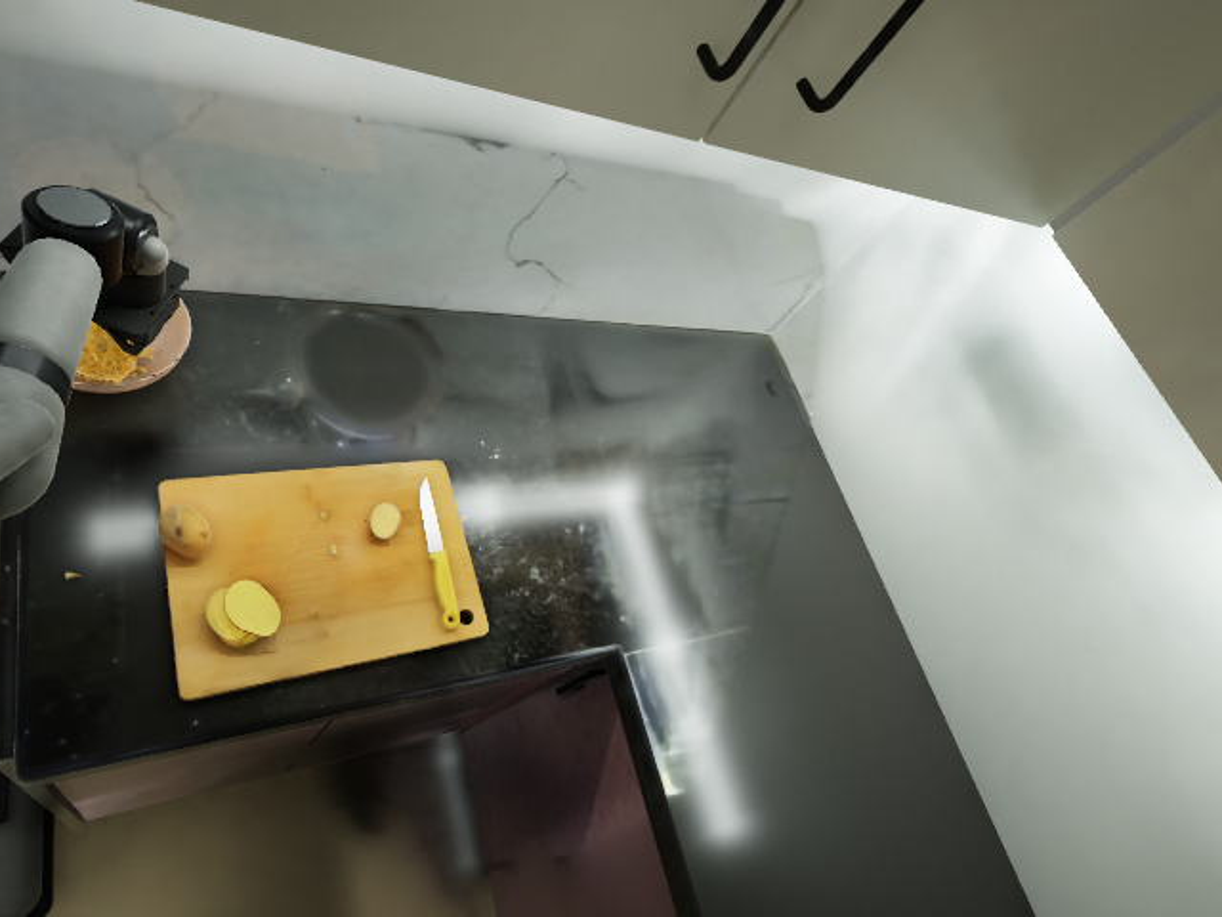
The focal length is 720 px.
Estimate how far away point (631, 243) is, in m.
1.077
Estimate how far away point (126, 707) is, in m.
0.680
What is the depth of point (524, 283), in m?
1.088
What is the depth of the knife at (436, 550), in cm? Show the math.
True size ≈ 19.2 cm
Edges: (422, 482), (452, 628)
Size in the image = √((452 - 422)² + (628 - 482)²) = 149 px
Distance = focal length × true size / size in the image = 720 × 19.2 / 149 = 92.8 cm
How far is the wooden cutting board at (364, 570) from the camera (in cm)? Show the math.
True size ≈ 32.8 cm
Edges: (168, 591), (471, 560)
Size in the image = √((471 - 168)² + (591 - 560)²) = 305 px
Distance = focal length × true size / size in the image = 720 × 32.8 / 305 = 77.4 cm
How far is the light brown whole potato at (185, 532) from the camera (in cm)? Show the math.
True size ≈ 6.0 cm
Edges: (164, 511), (205, 552)
Size in the image = √((205 - 164)² + (552 - 511)²) = 58 px
Distance = focal length × true size / size in the image = 720 × 6.0 / 58 = 74.5 cm
